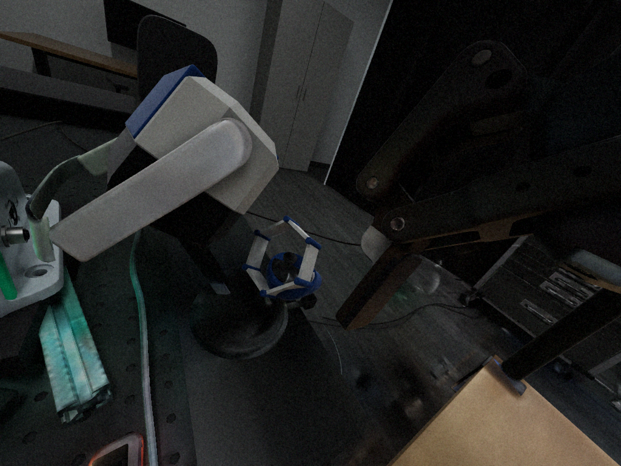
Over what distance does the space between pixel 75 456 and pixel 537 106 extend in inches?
11.56

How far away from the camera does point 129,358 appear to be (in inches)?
7.72

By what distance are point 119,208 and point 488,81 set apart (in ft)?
0.59

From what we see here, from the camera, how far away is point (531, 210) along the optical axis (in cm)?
5.2

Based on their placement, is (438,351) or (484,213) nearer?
(484,213)

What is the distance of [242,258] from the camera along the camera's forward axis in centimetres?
36.0

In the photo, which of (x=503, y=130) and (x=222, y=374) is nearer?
(x=503, y=130)

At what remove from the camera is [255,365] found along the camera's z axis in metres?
0.23

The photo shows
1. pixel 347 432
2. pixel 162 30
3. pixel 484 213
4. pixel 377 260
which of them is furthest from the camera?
pixel 162 30

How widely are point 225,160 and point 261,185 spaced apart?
5.2cm

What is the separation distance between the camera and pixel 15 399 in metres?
0.15

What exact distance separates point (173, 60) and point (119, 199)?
182.4cm

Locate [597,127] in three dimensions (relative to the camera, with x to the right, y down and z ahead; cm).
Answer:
(6.6, -2.4, 5.2)

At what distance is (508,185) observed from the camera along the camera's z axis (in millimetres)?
54

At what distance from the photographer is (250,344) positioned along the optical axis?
24.2 cm

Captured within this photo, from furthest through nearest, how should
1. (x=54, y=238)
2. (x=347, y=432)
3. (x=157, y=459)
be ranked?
(x=347, y=432)
(x=157, y=459)
(x=54, y=238)

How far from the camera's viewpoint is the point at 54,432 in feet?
0.49

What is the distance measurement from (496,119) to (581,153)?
3.0 cm

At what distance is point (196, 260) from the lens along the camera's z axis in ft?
0.82

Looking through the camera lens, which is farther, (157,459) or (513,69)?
(157,459)

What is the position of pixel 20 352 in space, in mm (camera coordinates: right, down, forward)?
(-194, 80, 149)

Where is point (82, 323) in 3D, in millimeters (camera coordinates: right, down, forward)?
(-188, 74, 184)

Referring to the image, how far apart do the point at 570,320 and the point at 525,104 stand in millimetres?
386
